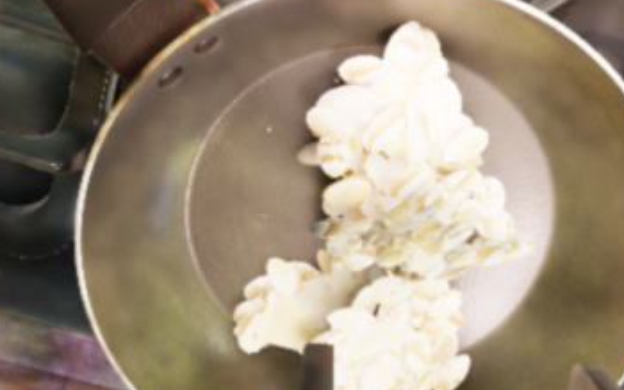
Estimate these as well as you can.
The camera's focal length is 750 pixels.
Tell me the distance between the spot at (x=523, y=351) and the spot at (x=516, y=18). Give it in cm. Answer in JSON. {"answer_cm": 14.0}
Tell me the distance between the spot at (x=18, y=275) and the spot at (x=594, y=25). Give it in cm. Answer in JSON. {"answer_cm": 29.3}
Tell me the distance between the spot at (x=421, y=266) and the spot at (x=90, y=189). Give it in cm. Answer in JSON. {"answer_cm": 11.0}
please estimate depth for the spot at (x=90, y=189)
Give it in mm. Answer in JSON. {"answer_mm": 244}
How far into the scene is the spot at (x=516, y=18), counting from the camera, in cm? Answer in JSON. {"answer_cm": 22.3}
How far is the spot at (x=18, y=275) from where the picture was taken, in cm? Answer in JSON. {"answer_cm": 37.3}
